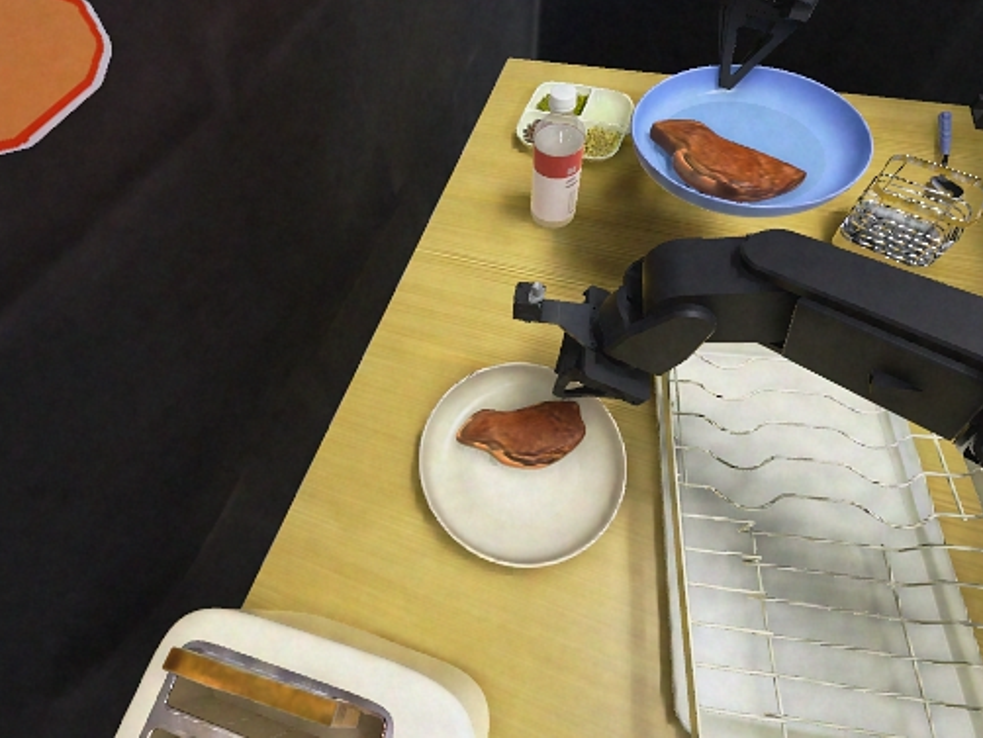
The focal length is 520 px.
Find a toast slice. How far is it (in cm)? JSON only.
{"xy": [312, 709], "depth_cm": 30.0}
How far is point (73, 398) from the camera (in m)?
0.400
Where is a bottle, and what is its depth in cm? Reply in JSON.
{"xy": [549, 173], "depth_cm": 64.6}
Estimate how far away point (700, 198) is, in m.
0.465
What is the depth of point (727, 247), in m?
0.374
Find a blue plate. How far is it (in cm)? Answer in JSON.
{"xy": [831, 130], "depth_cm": 51.9}
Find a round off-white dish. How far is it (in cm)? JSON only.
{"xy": [490, 517], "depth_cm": 53.1}
